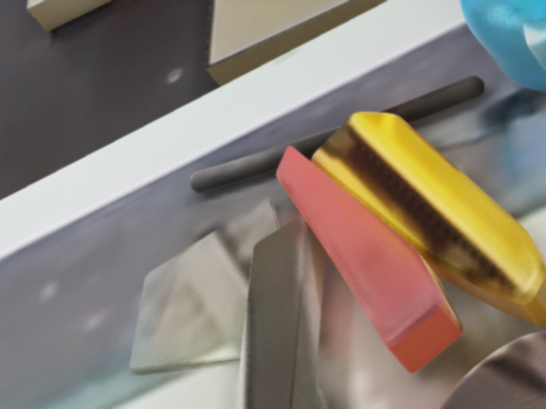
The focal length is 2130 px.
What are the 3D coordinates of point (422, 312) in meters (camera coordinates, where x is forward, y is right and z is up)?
(0.699, 0.049, -0.036)

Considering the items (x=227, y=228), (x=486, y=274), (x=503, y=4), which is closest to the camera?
(x=486, y=274)

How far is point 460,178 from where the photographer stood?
0.741 metres

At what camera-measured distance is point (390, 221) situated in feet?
2.451

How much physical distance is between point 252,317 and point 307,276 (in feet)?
0.079

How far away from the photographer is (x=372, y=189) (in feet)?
2.506

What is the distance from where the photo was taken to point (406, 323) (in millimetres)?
700

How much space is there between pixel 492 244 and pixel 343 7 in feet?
1.322

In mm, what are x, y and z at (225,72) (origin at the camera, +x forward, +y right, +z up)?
(1127, -25, 70)

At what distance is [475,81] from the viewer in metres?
0.785

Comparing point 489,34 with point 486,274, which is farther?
point 489,34

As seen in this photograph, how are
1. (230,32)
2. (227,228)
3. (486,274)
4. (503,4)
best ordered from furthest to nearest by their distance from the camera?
(230,32), (227,228), (503,4), (486,274)

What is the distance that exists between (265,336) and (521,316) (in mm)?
94

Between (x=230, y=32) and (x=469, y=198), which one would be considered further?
(x=230, y=32)

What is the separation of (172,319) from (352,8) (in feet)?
1.102

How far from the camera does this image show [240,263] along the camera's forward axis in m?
0.801

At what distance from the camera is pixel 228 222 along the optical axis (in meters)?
0.822

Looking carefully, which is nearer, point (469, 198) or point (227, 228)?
point (469, 198)

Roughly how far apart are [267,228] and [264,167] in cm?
3.2

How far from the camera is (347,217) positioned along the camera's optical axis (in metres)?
0.753

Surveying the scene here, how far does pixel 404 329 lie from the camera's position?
69.8 cm

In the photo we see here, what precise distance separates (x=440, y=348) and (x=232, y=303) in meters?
0.109

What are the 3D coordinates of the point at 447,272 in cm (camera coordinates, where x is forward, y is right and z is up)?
(71.8, 5.9, -2.3)
